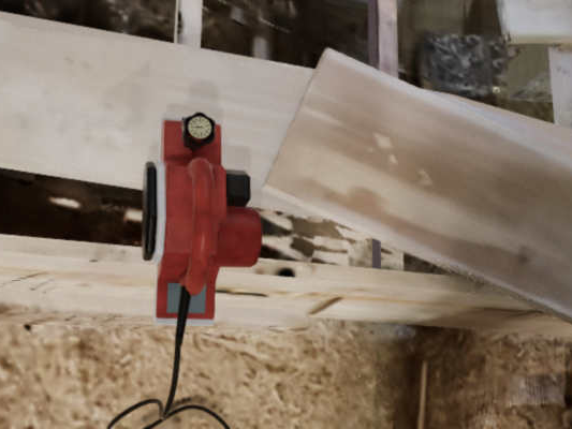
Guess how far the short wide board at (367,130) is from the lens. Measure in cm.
Roughly 118.0 centimetres
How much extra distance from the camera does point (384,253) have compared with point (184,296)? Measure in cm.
Roughly 22.1 centimetres
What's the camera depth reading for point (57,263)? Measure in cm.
Roughly 109.4 centimetres
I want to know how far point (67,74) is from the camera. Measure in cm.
Roughly 113.0 centimetres
